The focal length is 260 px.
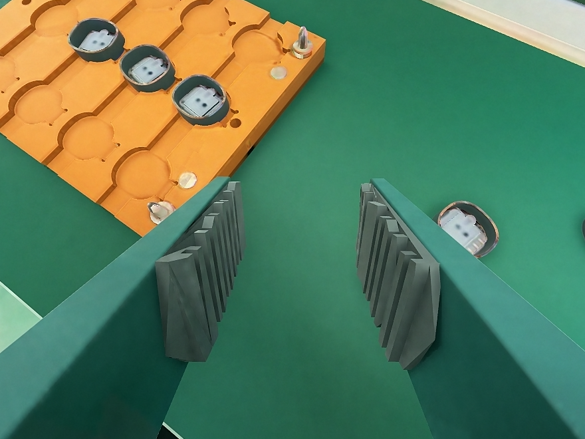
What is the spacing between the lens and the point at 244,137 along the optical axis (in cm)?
13.6

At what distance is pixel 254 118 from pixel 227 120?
16 mm

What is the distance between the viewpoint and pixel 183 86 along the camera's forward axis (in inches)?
5.67

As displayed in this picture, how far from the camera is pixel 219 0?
6.74 inches

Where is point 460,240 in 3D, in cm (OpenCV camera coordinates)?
(8.5, 1.1, 12.8)

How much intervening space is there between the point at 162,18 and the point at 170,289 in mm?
193

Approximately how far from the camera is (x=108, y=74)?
0.151 meters

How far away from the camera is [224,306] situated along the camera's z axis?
0.060 meters

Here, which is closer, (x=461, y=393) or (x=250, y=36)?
(x=461, y=393)

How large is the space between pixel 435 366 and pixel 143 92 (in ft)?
0.582

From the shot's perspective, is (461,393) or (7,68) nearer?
(461,393)

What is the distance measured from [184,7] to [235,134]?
99 millimetres

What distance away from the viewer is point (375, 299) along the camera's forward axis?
0.057 m

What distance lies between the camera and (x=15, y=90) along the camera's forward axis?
0.149 m

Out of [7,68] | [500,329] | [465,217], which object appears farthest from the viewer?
[7,68]

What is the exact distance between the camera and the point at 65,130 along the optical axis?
14.3 centimetres

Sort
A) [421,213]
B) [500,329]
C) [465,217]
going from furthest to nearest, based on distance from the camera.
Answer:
[465,217] → [421,213] → [500,329]

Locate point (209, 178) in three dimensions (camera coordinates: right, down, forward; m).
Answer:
(-0.042, -0.020, 0.129)

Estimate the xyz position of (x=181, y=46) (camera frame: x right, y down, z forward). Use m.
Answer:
(-0.067, -0.104, 0.160)

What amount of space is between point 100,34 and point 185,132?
3.52 inches

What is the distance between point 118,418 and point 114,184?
5.10 inches

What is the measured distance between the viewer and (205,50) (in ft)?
0.508
